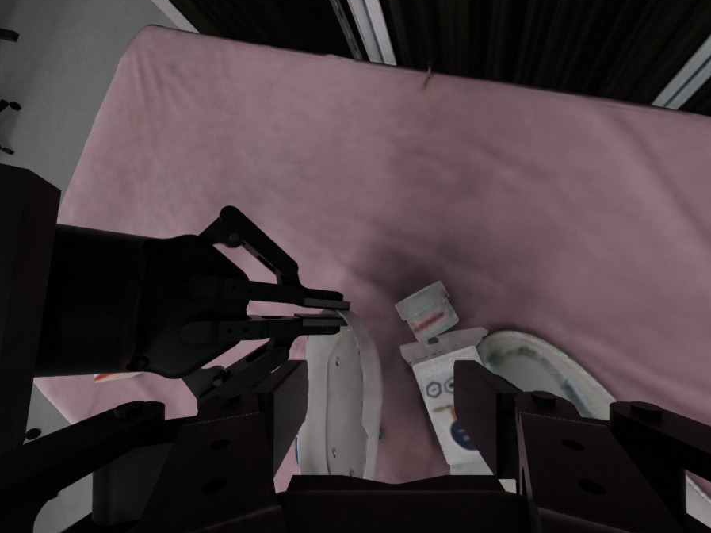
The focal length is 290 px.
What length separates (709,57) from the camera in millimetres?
578

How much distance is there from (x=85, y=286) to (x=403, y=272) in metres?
0.274

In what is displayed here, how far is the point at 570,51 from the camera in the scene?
60.2 centimetres

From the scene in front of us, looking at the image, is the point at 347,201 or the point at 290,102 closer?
the point at 347,201

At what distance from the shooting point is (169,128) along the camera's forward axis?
1.794 ft

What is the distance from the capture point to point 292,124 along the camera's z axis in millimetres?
442

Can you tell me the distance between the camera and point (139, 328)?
0.512ft

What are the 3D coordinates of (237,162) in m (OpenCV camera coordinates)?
(-0.181, -0.162, 0.472)

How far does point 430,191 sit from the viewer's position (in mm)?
345

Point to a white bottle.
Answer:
(422,328)

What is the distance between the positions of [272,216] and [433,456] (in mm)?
369

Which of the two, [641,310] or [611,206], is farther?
[611,206]

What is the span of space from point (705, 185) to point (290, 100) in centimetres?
49.8

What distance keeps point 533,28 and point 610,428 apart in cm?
76.6

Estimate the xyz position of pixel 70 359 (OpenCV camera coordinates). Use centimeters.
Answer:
(-12.5, 4.2, 13.3)

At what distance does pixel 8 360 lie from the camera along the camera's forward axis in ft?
0.308

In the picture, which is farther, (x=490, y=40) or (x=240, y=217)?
(x=490, y=40)

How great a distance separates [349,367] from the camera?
0.754 ft
